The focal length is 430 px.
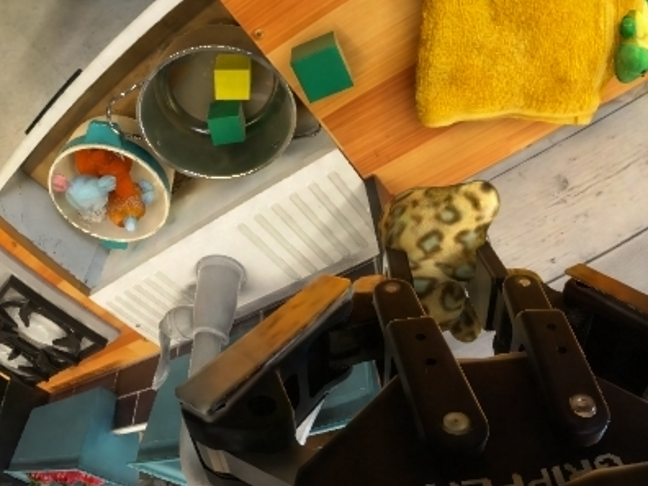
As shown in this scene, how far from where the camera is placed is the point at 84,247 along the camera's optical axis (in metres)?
0.448

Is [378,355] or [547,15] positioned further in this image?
[547,15]

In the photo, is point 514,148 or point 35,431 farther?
point 35,431

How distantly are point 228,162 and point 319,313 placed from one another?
30.0cm

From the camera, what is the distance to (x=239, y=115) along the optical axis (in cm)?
36.2

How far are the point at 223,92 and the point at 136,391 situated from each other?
36.9 cm

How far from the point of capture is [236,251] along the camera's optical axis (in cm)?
37.9

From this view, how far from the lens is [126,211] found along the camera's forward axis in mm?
413

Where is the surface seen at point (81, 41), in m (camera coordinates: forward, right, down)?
(0.748, -0.527, -0.416)

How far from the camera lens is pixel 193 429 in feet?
0.262

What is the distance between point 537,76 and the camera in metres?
0.246

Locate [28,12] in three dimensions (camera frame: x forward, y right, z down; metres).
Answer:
(0.681, -0.648, -0.477)

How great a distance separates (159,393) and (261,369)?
1.178 ft

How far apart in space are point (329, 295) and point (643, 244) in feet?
0.699

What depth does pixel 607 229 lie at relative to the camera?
231mm

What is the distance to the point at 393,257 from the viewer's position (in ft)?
0.480

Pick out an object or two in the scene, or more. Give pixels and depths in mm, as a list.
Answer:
- teal planter [66,427]: 454 mm
- green cube [328,71]: 236 mm

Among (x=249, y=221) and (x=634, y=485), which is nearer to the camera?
(x=634, y=485)
